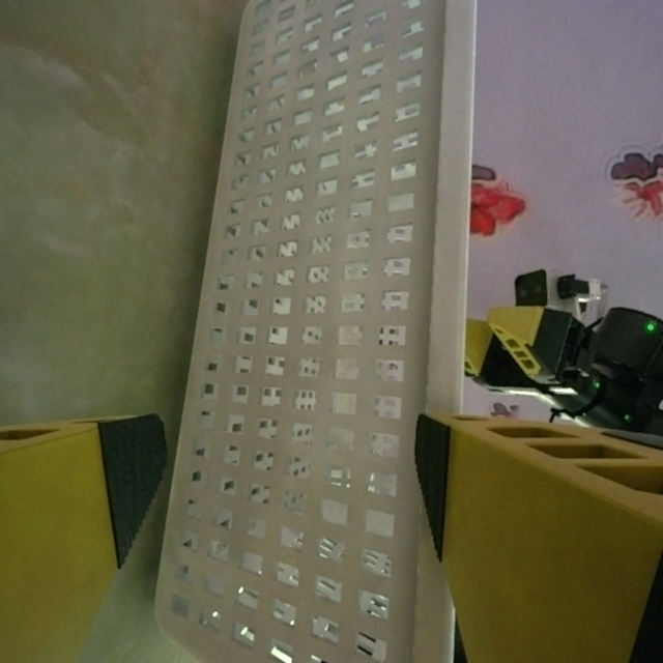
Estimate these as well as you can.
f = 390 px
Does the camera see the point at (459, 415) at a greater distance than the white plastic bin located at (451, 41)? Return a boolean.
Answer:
false
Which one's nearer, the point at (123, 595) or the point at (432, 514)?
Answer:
the point at (432, 514)
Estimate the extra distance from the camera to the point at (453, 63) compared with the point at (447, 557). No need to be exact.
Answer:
roughly 4cm
